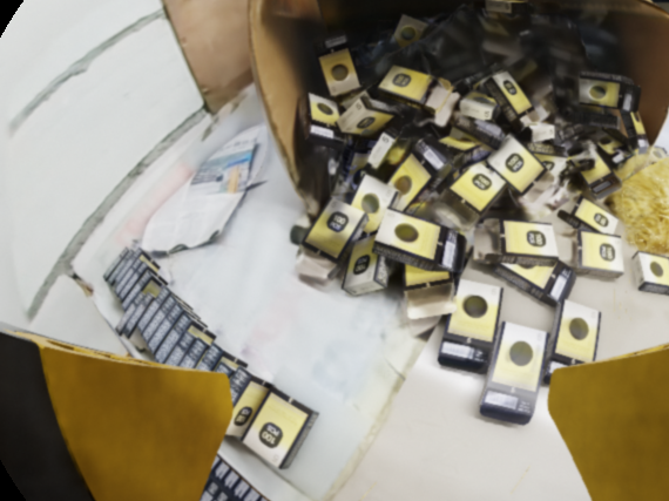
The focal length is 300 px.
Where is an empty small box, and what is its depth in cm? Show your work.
Location: (436, 288)
Edges: (403, 291), (454, 284)
Size in pixels = sqrt((454 - 403)^2 + (291 - 284)^2) = 51 px
Physical size: about 5.3 cm
Distance = focal length * physical size / size in pixels = 300 * 5.3 / 51 = 31.2 cm
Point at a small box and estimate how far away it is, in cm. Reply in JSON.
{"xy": [477, 99], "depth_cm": 34.6}
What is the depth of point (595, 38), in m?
0.337
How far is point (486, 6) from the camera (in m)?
0.314
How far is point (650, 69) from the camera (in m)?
0.258
